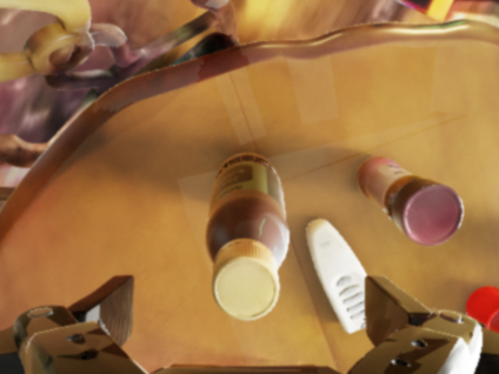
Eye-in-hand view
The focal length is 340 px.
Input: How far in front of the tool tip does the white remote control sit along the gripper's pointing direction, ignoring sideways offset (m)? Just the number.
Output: 0.227
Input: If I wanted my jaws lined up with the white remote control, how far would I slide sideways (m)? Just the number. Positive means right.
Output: +0.100
